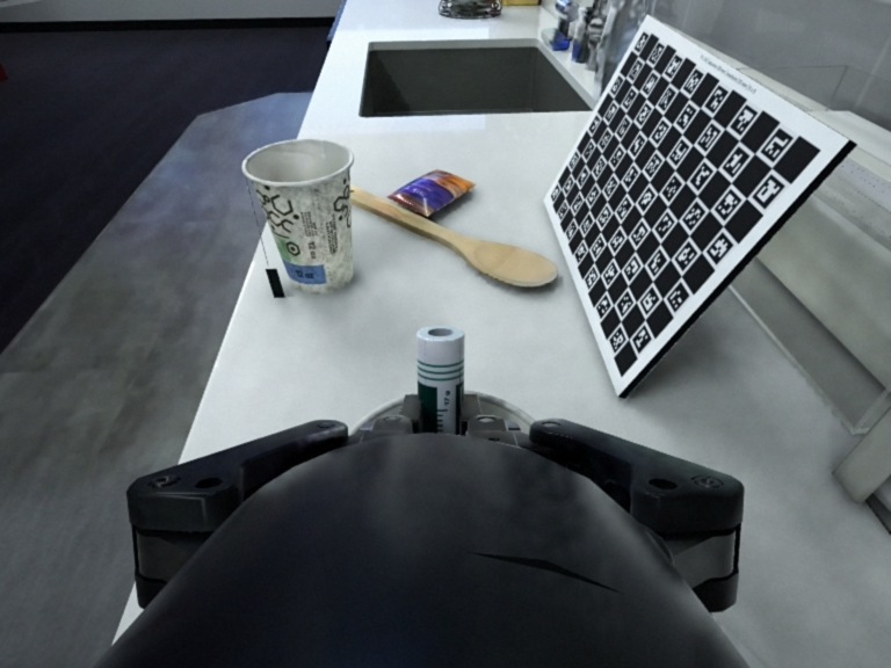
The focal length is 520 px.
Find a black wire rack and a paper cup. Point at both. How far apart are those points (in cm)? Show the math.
Black wire rack: at (482, 13), depth ≈ 144.3 cm
Paper cup: at (317, 208), depth ≈ 41.3 cm
Offset in the image plane ≈ 82.2 cm
Depth offset = 144.3 − 41.3 = 103.0 cm
Distance = √(offset in the image plane² + depth offset²) = √(82.2² + 103.0²) = 131.8 cm
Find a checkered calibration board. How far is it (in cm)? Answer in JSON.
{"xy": [683, 132], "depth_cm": 38.3}
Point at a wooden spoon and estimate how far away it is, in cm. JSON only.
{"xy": [513, 273], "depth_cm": 48.8}
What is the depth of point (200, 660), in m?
0.031
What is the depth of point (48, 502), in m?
1.258
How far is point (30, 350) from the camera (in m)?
1.665
